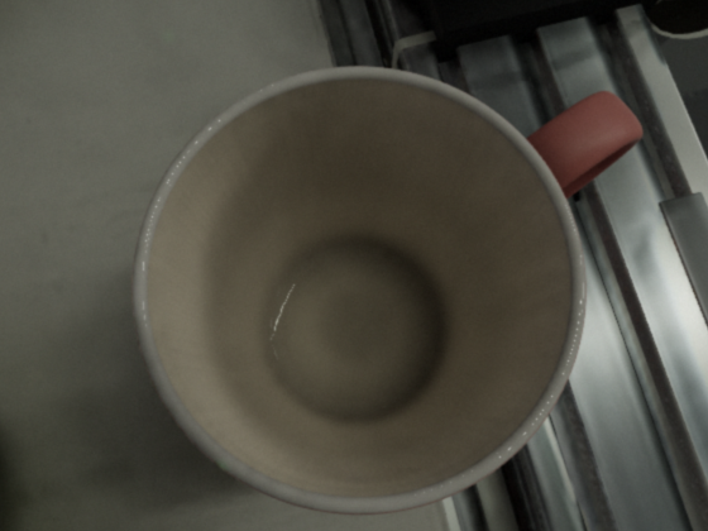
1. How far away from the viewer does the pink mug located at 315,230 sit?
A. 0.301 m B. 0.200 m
B. 0.200 m
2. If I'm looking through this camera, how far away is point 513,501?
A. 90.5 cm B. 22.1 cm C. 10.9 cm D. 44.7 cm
B. 22.1 cm
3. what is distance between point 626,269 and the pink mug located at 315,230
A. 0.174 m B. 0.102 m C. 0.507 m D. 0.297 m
B. 0.102 m
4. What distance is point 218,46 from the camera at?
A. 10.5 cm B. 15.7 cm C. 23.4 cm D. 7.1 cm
C. 23.4 cm
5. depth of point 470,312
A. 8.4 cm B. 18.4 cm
B. 18.4 cm
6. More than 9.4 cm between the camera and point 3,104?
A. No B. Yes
B. Yes
